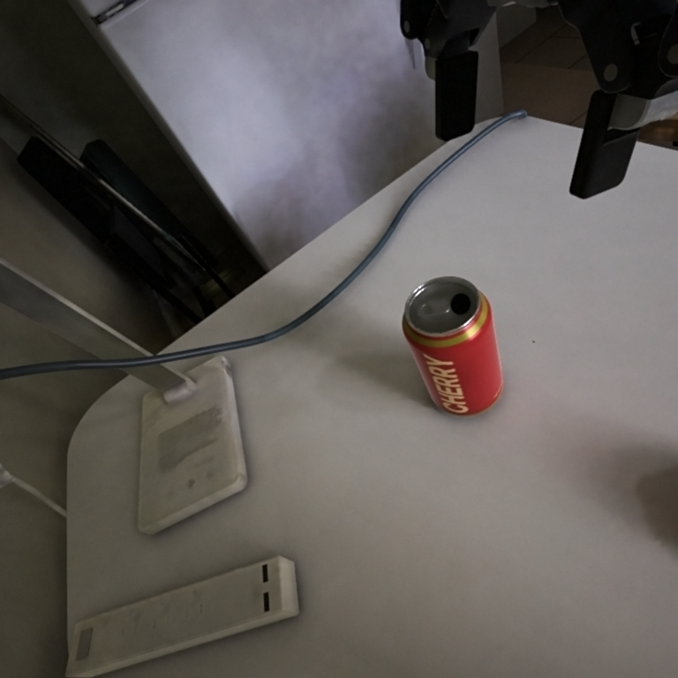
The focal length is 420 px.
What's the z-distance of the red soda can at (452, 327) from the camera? 29.1cm
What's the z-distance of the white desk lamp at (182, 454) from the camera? 44.9cm
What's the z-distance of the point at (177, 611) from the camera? 33.9cm
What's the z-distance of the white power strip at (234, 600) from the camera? 32.7cm
